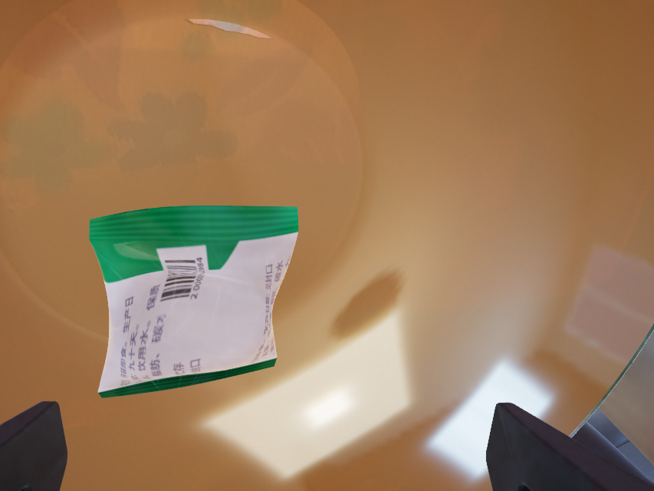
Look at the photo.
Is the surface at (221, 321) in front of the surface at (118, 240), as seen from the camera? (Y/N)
N

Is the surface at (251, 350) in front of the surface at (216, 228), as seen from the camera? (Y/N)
N

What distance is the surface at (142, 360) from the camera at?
19.2cm

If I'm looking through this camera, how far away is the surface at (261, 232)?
19.3cm

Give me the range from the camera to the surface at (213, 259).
18.1cm

